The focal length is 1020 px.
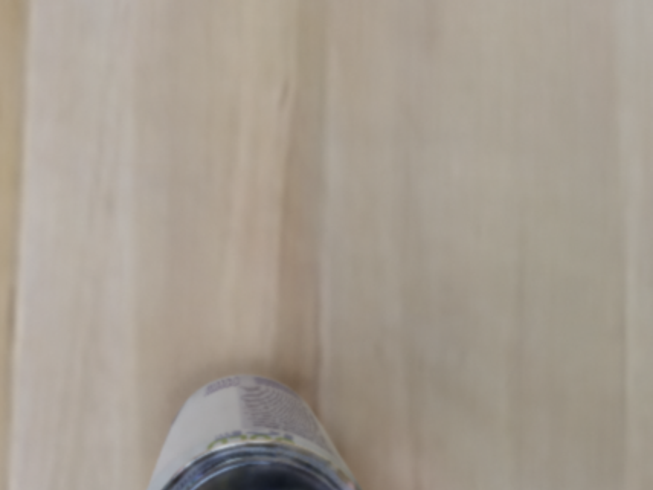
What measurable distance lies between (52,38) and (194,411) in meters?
0.14

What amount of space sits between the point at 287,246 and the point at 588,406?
11.2 cm

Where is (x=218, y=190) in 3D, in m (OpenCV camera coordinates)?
(-0.036, -0.018, 0.339)

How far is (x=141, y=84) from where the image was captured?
0.34 metres

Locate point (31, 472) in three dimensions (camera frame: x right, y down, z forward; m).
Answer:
(-0.097, 0.074, 0.330)

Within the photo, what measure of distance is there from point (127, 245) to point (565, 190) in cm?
14.8

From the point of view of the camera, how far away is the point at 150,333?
33.5 centimetres

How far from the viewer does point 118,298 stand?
1.096 ft

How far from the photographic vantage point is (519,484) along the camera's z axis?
0.35 meters

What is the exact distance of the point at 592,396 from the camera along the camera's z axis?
1.147 feet

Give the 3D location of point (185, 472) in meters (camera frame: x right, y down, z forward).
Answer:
(-0.028, 0.045, 0.201)

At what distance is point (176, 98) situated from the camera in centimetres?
33.8

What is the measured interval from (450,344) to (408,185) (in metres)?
0.05

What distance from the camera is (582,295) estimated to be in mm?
350

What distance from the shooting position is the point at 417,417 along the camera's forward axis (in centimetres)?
34.3

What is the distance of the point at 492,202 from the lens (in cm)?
34.8
